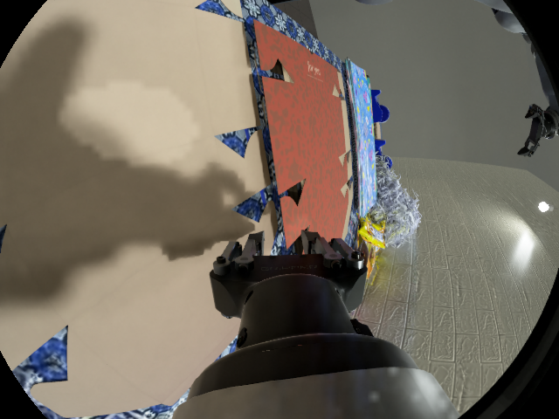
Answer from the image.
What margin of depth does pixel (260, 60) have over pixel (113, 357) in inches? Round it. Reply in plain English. I'd say 4 in.
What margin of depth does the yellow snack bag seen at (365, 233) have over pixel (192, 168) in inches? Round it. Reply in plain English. I'd say 22 in.
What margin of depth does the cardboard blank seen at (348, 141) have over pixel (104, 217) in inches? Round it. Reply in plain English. I'd say 16 in.
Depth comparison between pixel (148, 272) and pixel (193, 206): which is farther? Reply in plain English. Pixel (193, 206) is further.
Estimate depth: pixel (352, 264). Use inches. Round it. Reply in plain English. Estimated at 5 in.
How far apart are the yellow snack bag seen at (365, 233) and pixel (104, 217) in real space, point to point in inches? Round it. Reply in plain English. Best guess: 29 in.
